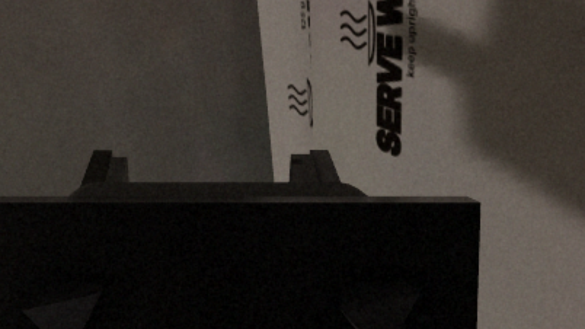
what is distance of the surface at column 274, row 19 to the camera
Say it as you would aloud.
=> eleven inches
Of the surface at column 216, row 2 and the surface at column 380, row 32, which sits deeper in the scene?
=> the surface at column 216, row 2
What's the z-distance of the surface at column 553, row 313 from the camera? Say it as you would aloud.
=> seven inches
Which of the surface at column 496, row 130 or the surface at column 61, row 99 is the shorter distance from the camera?
=> the surface at column 496, row 130
I want to know how far the surface at column 582, row 123 is from the camera. Say it as you would aloud.
=> seven inches
